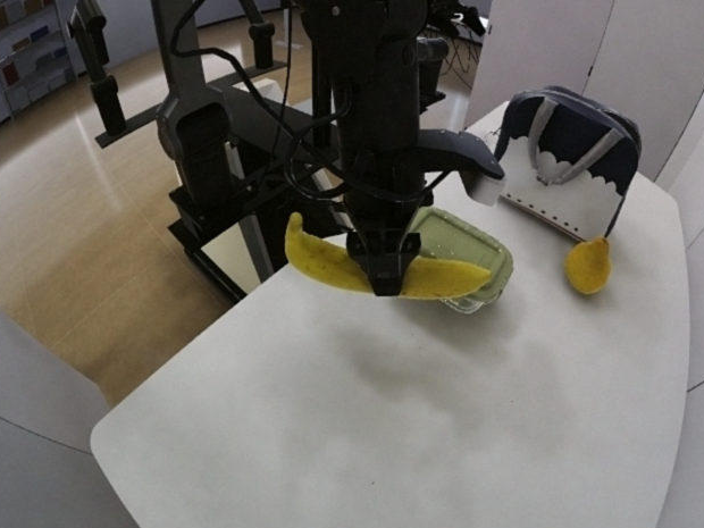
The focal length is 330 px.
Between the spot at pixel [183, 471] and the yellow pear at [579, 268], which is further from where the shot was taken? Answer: yellow pear at [579, 268]
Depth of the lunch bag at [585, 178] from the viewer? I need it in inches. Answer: 15.3
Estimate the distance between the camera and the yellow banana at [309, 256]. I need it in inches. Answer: 10.7
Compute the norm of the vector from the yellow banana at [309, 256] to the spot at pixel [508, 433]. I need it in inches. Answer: 10.6
